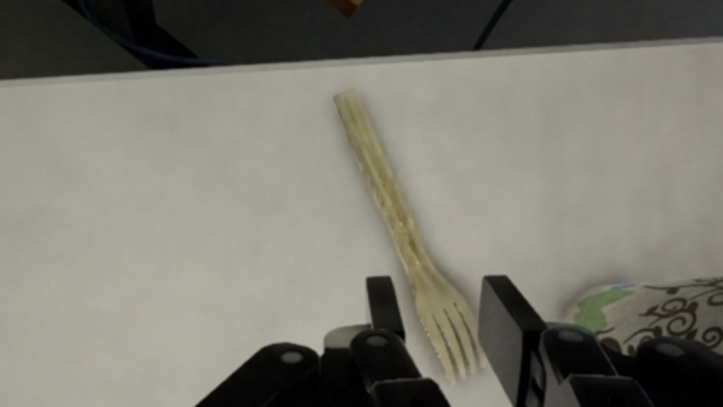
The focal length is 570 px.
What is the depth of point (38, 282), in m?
0.240
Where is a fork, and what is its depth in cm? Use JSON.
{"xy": [436, 295], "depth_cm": 27.1}
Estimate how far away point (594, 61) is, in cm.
30.1
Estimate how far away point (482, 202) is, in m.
0.287
